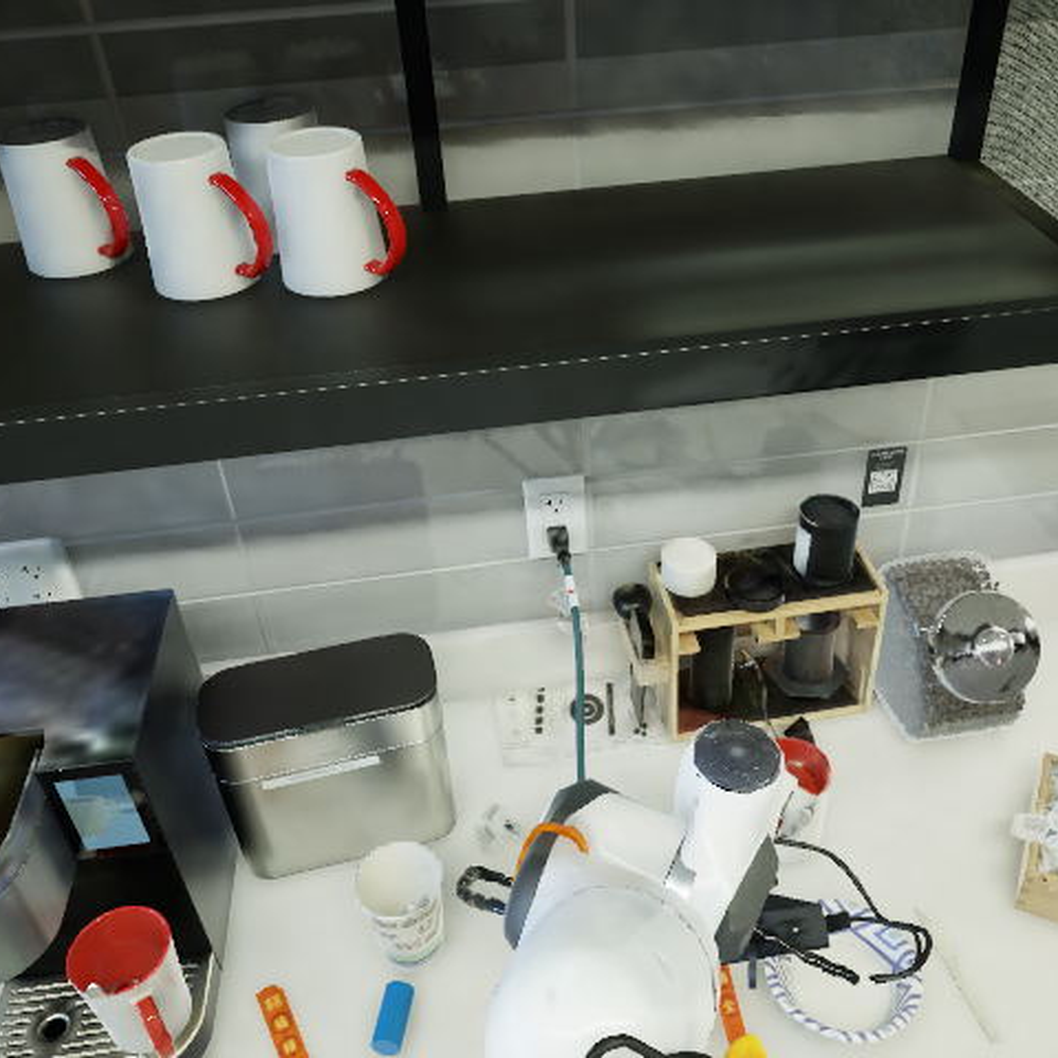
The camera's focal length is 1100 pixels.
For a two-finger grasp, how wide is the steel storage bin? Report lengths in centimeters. 23.6
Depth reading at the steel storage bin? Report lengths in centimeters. 113.6
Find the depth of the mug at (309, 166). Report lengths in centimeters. 82.9
